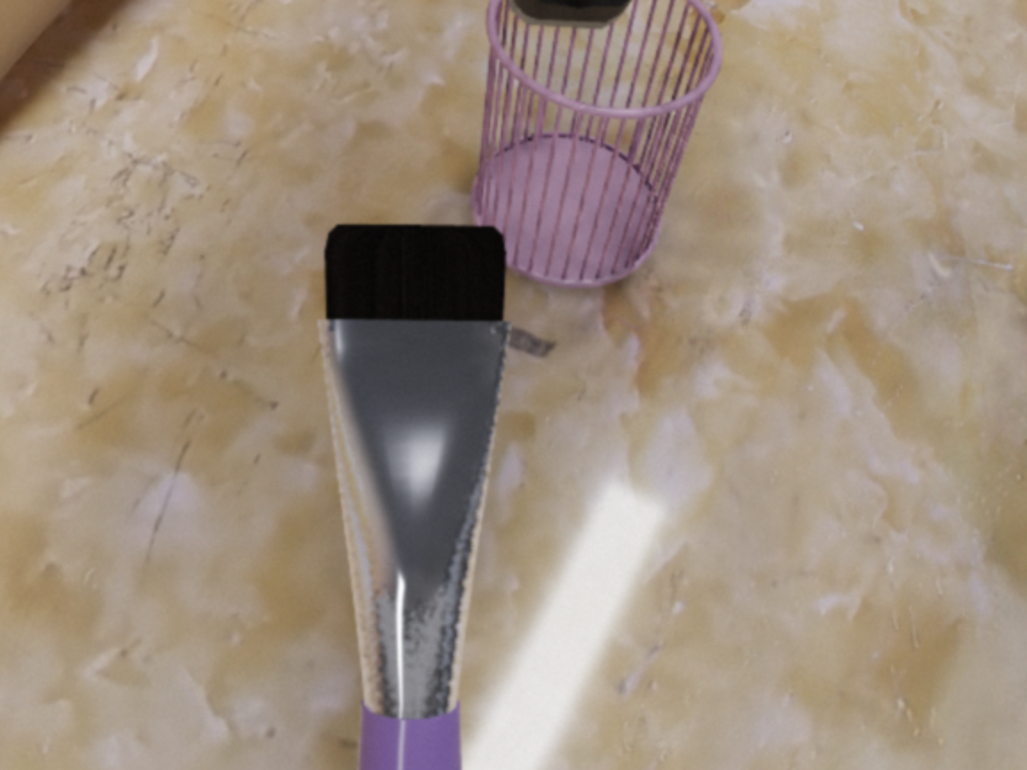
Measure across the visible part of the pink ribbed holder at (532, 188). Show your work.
True size ≈ 7.2 cm
Edges: (483, 115), (691, 133)
Size in the image = √((691 - 483)² + (133 - 115)²) = 209 px
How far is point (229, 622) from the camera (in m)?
0.338
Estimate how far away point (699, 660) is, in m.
0.334
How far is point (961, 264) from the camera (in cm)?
40.7
